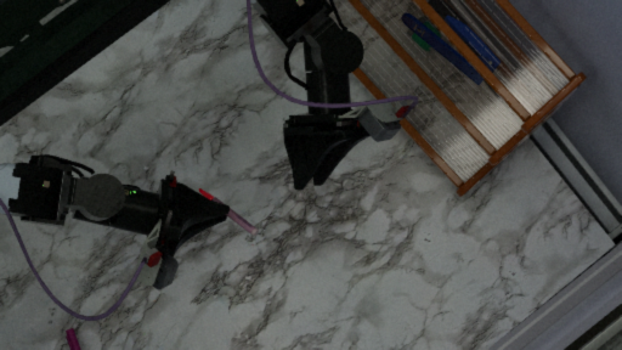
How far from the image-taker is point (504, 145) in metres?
2.945

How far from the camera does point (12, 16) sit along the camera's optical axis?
3.115 meters

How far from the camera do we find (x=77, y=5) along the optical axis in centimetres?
312.6

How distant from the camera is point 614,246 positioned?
3123 millimetres

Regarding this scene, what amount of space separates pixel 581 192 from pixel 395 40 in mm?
407

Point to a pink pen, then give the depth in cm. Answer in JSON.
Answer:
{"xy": [243, 221], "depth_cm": 281.2}

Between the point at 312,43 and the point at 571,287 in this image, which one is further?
the point at 571,287

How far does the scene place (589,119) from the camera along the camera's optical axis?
303.1 centimetres

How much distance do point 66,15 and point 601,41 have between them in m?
0.826

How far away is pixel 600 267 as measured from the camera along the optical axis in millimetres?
3103

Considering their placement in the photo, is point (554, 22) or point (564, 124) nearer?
point (554, 22)

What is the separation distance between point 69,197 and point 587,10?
0.715 meters

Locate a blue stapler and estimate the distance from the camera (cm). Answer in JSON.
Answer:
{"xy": [414, 24], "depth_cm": 295.0}

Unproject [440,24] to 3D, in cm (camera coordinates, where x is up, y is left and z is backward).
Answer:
(20.2, -17.5, -283.8)

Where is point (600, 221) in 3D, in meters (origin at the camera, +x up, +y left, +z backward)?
(-0.070, -0.435, -3.156)

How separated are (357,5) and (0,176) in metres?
0.593

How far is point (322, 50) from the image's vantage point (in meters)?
2.667

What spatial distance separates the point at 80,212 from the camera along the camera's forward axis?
2.710m

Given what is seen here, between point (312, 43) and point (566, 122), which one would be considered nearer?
point (312, 43)
